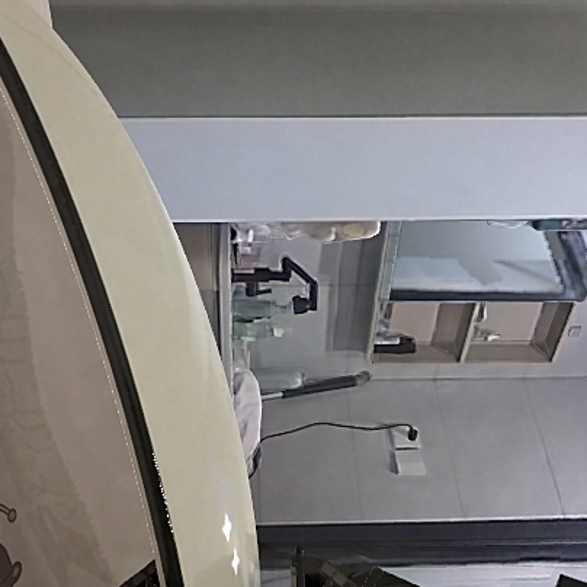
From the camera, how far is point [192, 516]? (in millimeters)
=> 100
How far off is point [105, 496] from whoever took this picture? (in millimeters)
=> 188
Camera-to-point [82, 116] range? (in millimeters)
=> 112
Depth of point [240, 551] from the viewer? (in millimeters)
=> 113
